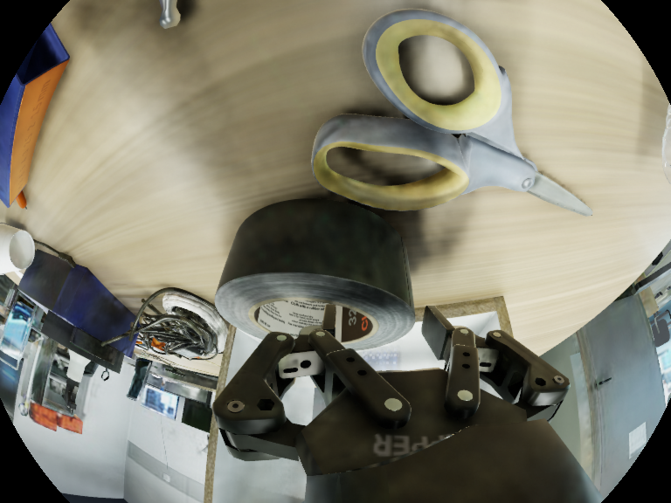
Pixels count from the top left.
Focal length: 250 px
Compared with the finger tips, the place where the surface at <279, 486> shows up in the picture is lower.
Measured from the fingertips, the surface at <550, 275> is 18.4 cm away.
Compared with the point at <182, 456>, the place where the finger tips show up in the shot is higher.
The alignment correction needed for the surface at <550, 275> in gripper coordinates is 18.2 cm right and 1.6 cm up.
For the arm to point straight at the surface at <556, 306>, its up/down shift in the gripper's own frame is 4.5 cm down.
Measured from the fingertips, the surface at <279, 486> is 35.8 cm away.
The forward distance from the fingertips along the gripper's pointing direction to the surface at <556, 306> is 6.9 cm.
